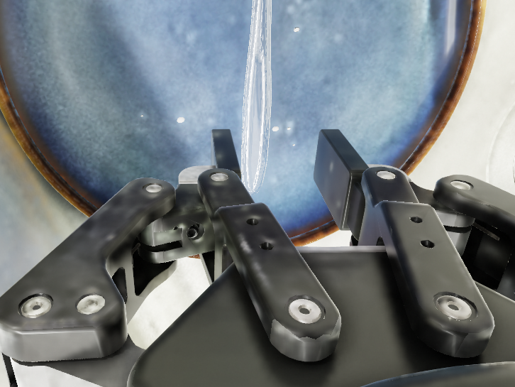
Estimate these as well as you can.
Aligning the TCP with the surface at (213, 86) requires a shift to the left.
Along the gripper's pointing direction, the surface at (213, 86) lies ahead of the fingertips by 5.4 centimeters.
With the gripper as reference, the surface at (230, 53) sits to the left.
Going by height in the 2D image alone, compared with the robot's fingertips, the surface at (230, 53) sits higher.
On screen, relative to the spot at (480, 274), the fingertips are higher.
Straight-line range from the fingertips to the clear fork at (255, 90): 4.5 centimeters.
